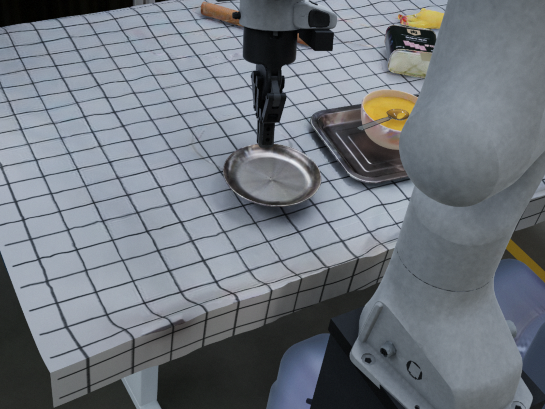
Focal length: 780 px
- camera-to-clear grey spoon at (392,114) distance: 1.235 m
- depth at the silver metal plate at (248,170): 1.118 m
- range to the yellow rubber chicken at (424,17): 1.550 m
